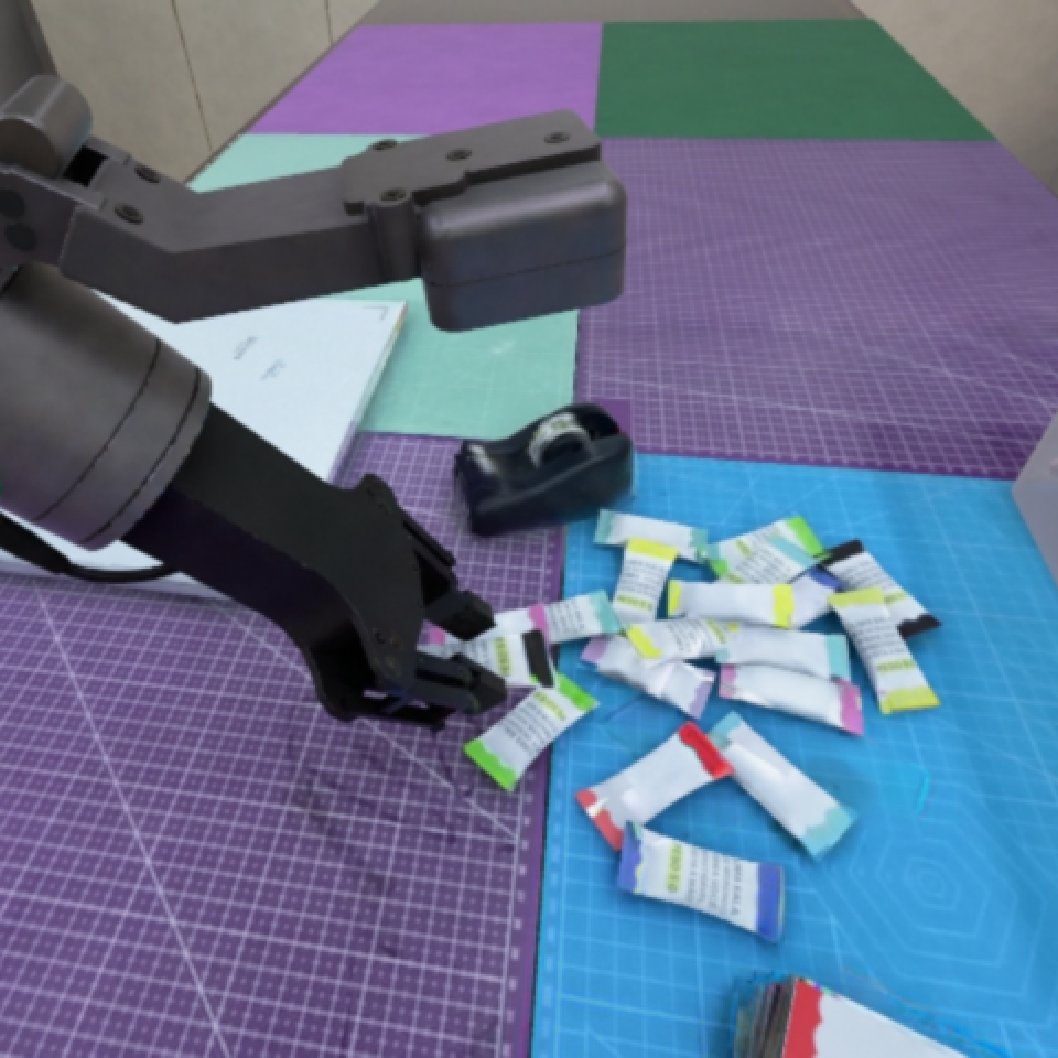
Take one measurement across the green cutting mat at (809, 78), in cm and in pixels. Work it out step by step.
Actual size ≈ 44.6 cm
Edges: (599, 77), (936, 80)
Apparent size = √((936 - 599)² + (80 - 77)²) = 337 px
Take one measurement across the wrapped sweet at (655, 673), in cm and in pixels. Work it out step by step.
Actual size ≈ 6.0 cm
Edges: (586, 644), (707, 696)
Apparent size = √((707 - 586)² + (696 - 644)²) = 132 px
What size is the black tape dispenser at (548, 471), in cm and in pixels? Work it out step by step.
Actual size ≈ 10.4 cm
Edges: (456, 502), (632, 444)
Apparent size = √((632 - 456)² + (502 - 444)²) = 185 px
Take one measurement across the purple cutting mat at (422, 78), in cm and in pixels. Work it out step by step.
Actual size ≈ 44.4 cm
Edges: (302, 80), (597, 76)
Apparent size = √((597 - 302)² + (80 - 76)²) = 295 px
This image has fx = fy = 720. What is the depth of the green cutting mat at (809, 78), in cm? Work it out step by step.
Distance = focal length · actual size / apparent size = 720 · 44.6 / 337 = 95.3 cm
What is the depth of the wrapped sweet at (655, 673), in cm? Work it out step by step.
Distance = focal length · actual size / apparent size = 720 · 6.0 / 132 = 32.7 cm
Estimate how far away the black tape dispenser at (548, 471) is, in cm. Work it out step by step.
Distance = focal length · actual size / apparent size = 720 · 10.4 / 185 = 40.5 cm
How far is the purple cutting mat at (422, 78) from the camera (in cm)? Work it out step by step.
Distance = focal length · actual size / apparent size = 720 · 44.4 / 295 = 108.4 cm
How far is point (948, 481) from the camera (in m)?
0.432
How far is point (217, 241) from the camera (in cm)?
14.0
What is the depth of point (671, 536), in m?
0.395
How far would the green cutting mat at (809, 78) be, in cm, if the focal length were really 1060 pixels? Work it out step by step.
Distance = focal length · actual size / apparent size = 1060 · 44.6 / 337 = 140.3 cm
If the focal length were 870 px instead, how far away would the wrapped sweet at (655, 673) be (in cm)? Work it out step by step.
Distance = focal length · actual size / apparent size = 870 · 6.0 / 132 = 39.5 cm
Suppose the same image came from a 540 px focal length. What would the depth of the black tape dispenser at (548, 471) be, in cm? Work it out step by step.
Distance = focal length · actual size / apparent size = 540 · 10.4 / 185 = 30.4 cm
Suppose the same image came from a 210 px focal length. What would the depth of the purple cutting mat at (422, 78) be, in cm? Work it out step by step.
Distance = focal length · actual size / apparent size = 210 · 44.4 / 295 = 31.6 cm
